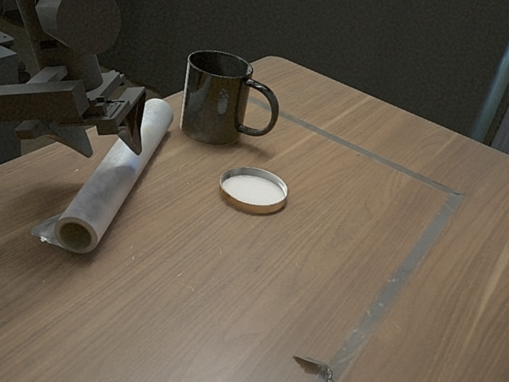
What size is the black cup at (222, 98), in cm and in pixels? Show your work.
Physical size ≈ 13.4 cm
Opposite edges: (183, 94), (278, 105)
Apparent size = √((278 - 183)² + (105 - 94)²) = 96 px
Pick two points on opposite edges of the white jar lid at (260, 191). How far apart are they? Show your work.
Physical size ≈ 8.9 cm
Opposite edges: (219, 183), (286, 196)
Apparent size = √((286 - 219)² + (196 - 183)²) = 68 px
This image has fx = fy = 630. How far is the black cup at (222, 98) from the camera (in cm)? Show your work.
Distance = focal length × physical size / apparent size = 630 × 13.4 / 96 = 87.9 cm
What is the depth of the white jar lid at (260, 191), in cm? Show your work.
Distance = focal length × physical size / apparent size = 630 × 8.9 / 68 = 82.5 cm
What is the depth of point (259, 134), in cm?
89.6
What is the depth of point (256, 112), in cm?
101.7
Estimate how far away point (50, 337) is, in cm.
56.2
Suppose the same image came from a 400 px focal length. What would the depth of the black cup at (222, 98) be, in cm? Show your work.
Distance = focal length × physical size / apparent size = 400 × 13.4 / 96 = 55.8 cm
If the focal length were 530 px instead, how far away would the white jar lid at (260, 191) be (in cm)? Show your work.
Distance = focal length × physical size / apparent size = 530 × 8.9 / 68 = 69.4 cm
